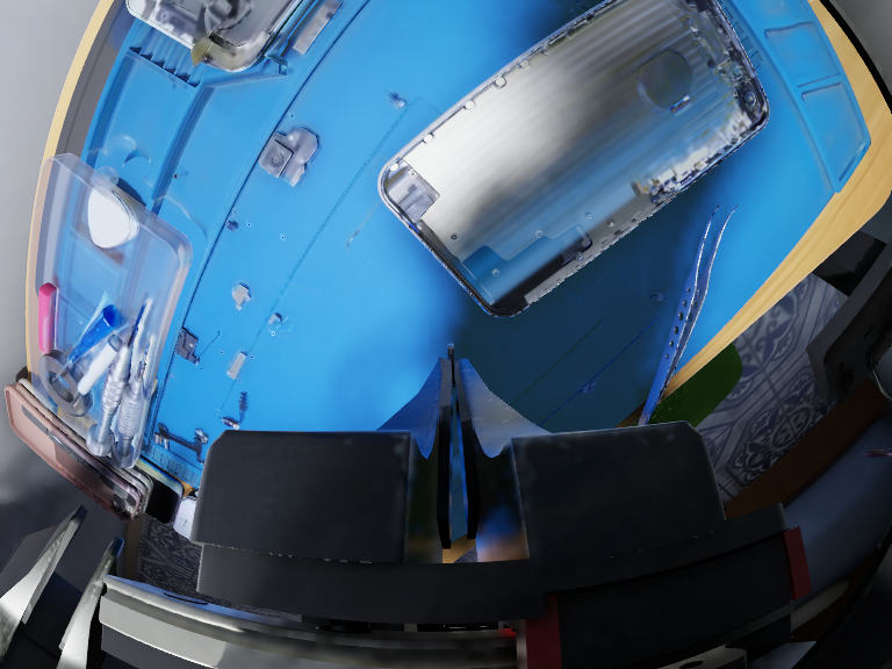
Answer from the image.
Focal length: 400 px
Relative to the end effector, the silver phone housing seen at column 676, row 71 falls on the right.
